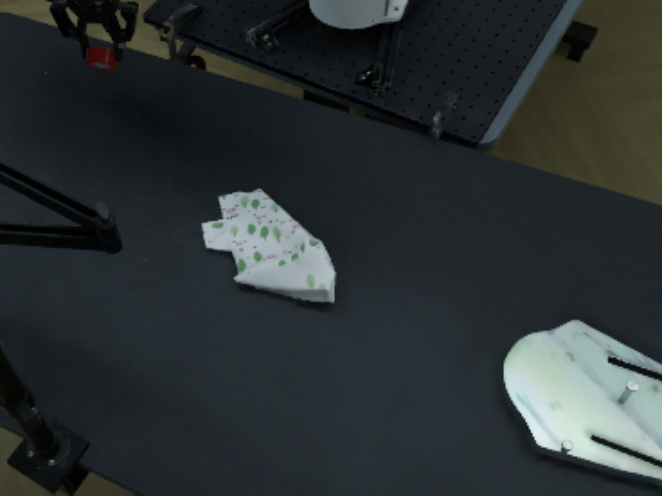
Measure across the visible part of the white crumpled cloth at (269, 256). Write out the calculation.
Physical size ≈ 11.5 cm
Edge pixels: (247, 283), (298, 223)
Apparent size = √((298 − 247)² + (283 − 223)²) = 79 px
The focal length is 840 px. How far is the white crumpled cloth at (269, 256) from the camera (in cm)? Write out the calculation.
Distance = focal length × physical size ÷ apparent size = 840 × 11.5 ÷ 79 = 122.3 cm
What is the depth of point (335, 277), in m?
1.189
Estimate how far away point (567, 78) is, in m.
2.383
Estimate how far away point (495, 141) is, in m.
1.340
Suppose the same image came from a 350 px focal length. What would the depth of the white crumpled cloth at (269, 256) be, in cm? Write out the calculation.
Distance = focal length × physical size ÷ apparent size = 350 × 11.5 ÷ 79 = 50.9 cm
